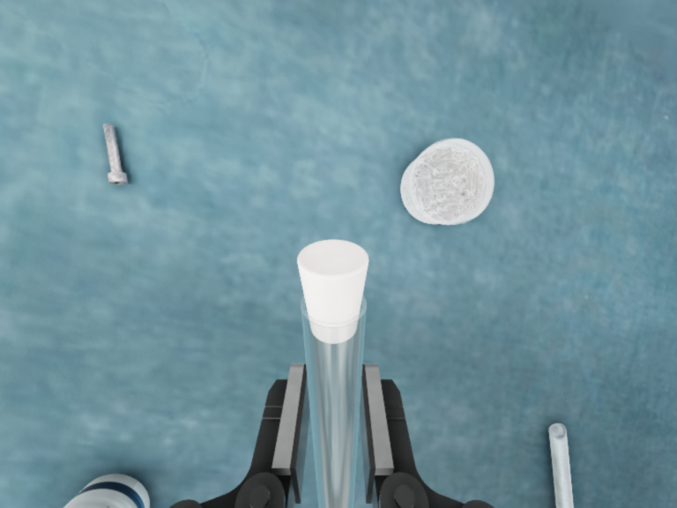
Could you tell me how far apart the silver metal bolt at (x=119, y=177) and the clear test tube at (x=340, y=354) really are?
8.5 inches
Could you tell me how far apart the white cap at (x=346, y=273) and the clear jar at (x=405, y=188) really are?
7.0 inches
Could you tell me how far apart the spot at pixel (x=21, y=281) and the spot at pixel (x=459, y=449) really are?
14.8 inches
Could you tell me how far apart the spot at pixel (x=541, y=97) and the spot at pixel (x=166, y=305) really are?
14.1 inches
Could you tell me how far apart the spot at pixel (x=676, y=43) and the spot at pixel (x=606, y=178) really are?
5.5 inches
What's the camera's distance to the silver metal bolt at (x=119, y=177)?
8.4 inches
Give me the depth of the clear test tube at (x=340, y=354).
3.5 inches
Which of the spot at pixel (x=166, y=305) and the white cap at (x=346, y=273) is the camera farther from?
The spot at pixel (x=166, y=305)
